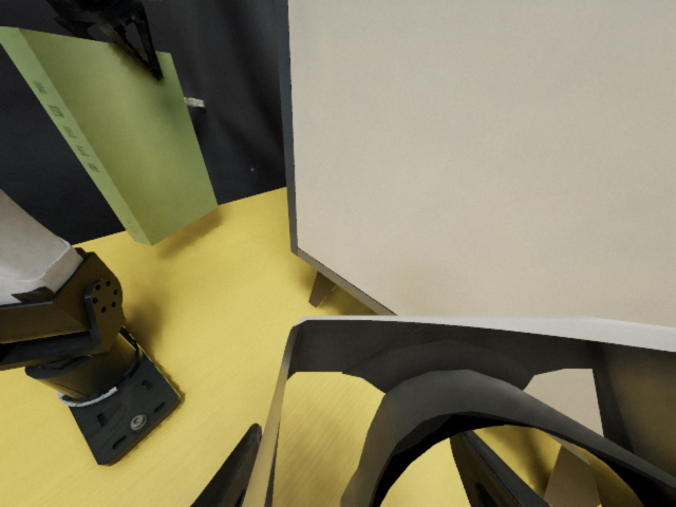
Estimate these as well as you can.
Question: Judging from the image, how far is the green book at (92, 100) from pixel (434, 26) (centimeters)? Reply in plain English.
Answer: A string stretched from the green book at (92, 100) to pixel (434, 26) would measure 39.9cm.

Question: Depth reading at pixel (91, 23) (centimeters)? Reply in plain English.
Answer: Pixel (91, 23) lies at roughly 27.6cm from the camera.

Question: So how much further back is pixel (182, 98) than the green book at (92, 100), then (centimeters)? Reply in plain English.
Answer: Measured from the camera, pixel (182, 98) sits behind the green book at (92, 100) by 10.4cm.

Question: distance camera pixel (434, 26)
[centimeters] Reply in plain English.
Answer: In this image, the depth of pixel (434, 26) is roughly 10.3cm.

